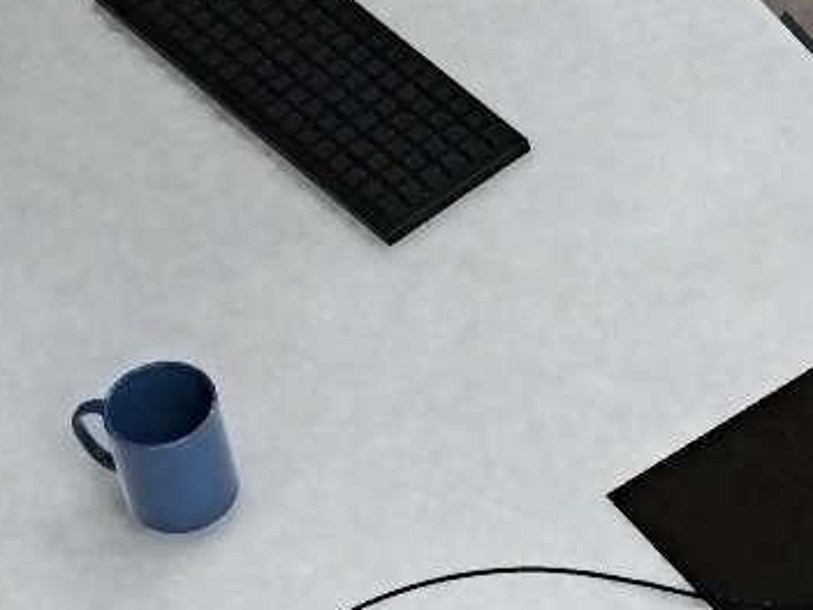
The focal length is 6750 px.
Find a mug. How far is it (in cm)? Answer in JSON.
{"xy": [172, 427], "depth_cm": 466.1}
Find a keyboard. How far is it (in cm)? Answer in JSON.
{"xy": [211, 8], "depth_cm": 493.3}
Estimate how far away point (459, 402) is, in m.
4.68
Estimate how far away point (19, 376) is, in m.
4.76
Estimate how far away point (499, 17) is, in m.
4.91
